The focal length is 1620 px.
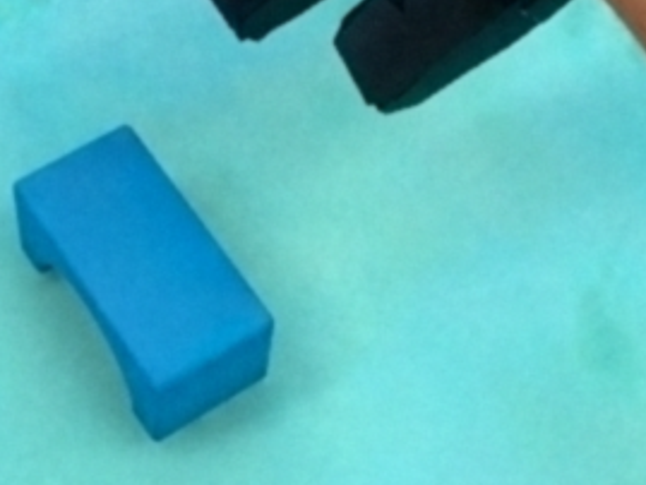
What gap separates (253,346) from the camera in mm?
342

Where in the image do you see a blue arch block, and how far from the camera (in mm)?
(114, 262), 341 mm

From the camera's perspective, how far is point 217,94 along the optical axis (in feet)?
1.310

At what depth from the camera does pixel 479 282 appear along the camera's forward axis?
0.381 m

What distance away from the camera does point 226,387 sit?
0.351 meters

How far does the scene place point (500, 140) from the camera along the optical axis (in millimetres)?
401

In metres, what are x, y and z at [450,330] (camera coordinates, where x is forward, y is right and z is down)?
(0.374, 0.029, 0.020)

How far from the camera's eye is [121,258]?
1.120 feet

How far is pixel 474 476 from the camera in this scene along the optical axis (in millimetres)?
358

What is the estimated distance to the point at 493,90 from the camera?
0.408 metres

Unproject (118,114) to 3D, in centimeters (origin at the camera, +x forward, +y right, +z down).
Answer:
(39.4, -5.0, -3.1)
